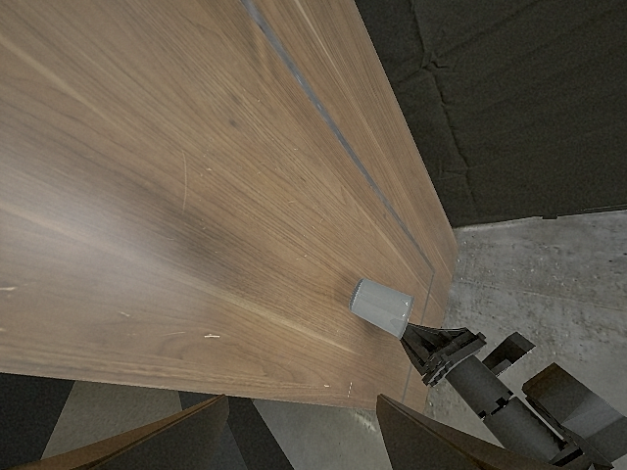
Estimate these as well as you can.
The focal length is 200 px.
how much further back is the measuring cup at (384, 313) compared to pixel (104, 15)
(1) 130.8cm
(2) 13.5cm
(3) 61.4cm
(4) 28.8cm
(2) 13.5cm

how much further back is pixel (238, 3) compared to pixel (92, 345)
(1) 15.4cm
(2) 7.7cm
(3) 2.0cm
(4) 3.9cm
(2) 7.7cm

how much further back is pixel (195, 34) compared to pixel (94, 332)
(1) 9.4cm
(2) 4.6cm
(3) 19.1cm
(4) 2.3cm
(2) 4.6cm

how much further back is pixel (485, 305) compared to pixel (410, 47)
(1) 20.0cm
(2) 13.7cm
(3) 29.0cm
(3) 29.0cm

